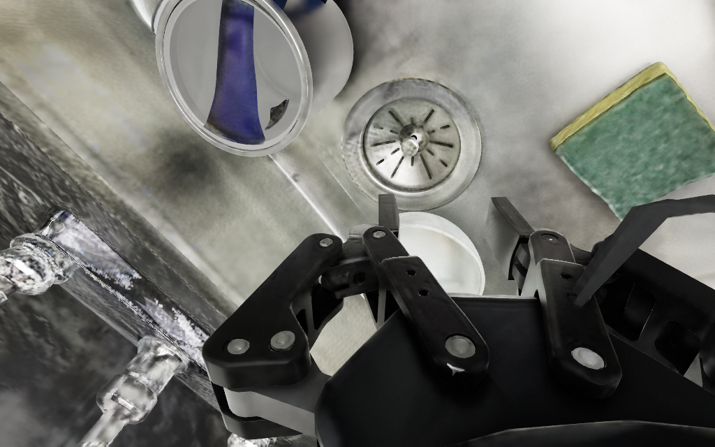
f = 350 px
[INFO] the spot at pixel (174, 235) depth value: 9.8 inches.
[INFO] the travel mug lid located at (204, 66) vs the sponge located at (644, 116) nearer camera: The travel mug lid.
[INFO] the spot at pixel (49, 343) or the spot at pixel (497, 428) in front: The spot at pixel (497, 428).
[INFO] the sponge located at (644, 116) to the travel mug lid located at (204, 66) dist: 10.8 inches.
